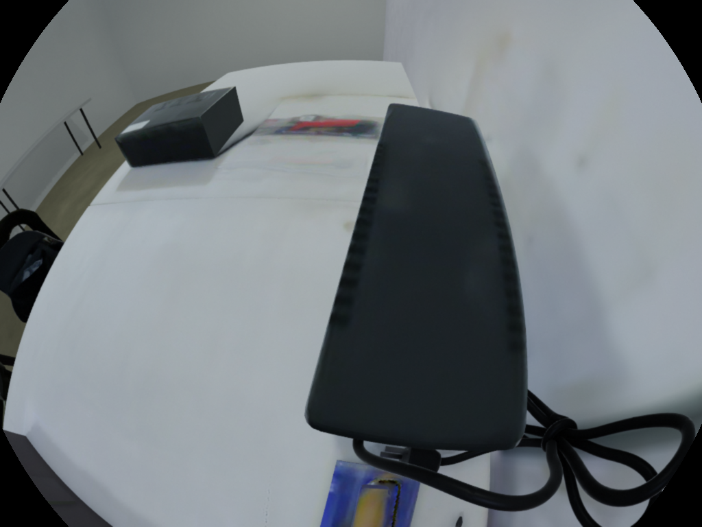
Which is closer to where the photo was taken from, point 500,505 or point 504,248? point 500,505
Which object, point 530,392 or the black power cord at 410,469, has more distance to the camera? point 530,392
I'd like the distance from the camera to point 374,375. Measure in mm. 94 millimetres
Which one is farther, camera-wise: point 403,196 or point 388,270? point 403,196
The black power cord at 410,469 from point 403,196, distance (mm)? 144 millimetres
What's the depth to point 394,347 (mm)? 100 millimetres
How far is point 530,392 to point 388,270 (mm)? 176 millimetres
